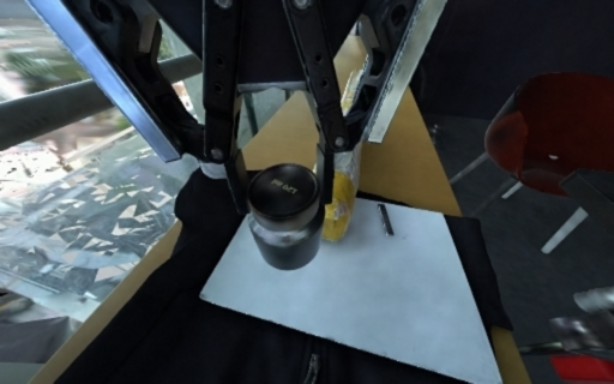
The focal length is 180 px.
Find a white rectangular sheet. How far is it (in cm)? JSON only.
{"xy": [368, 300], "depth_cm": 20.4}
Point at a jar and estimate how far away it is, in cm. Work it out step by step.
Pixel: (276, 246)
Endpoints: (255, 242), (322, 232)
Apparent span = √((322 − 255)² + (242 − 232)²) = 68 px
Real span ≈ 4.9 cm
Depth = focal length × real span ÷ apparent span = 180 × 4.9 ÷ 68 = 13.0 cm
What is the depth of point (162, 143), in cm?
8.0
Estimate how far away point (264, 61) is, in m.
0.075
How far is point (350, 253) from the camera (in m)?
0.242
